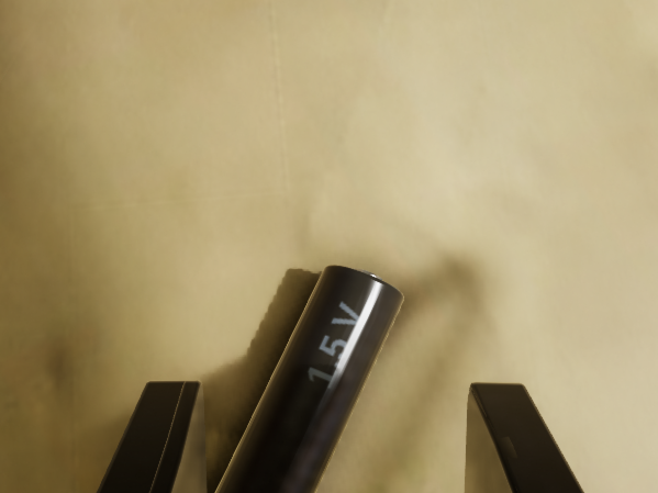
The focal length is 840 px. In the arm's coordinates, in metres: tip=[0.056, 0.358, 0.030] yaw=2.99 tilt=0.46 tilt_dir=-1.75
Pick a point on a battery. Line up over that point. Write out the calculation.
Battery: at (298, 432)
Going straight down, the gripper lands at: (327, 433)
Offset right in the image ≈ -0.004 m
Offset up in the image ≈ 0.000 m
Image right, in the arm's axes = (cos(yaw), sin(yaw)) = (cos(2.99), sin(2.99)) = (-0.989, 0.151)
Image up, in the arm's axes = (-sin(yaw), cos(yaw)) = (-0.151, -0.989)
Move = offset right × image right + offset up × image up = -0.004 × (-0.989, 0.151) + 0.000 × (-0.151, -0.989) = (0.004, -0.001) m
Target = tip + move = (0.056, 0.358) + (0.004, -0.001) = (0.060, 0.357) m
Distance to move = √(0.004² + (-0.001)²) = 0.004 m
Lined up before the move (within 0.02 m)? 0.004 < 0.02, so yes
